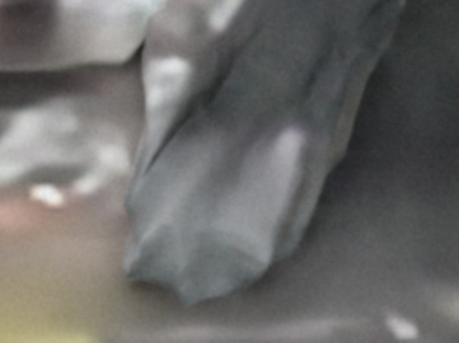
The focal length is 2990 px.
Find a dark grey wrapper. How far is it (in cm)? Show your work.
Pixel: (245, 178)
Opposite edges: (142, 66), (344, 153)
Size in pixels = √((344 − 142)² + (153 − 66)²) = 220 px
True size ≈ 7.6 cm
Depth = focal length × true size / size in pixels = 2990 × 7.6 / 220 = 103.3 cm
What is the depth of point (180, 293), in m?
0.972
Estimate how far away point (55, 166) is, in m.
1.000
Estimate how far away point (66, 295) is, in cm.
96.8
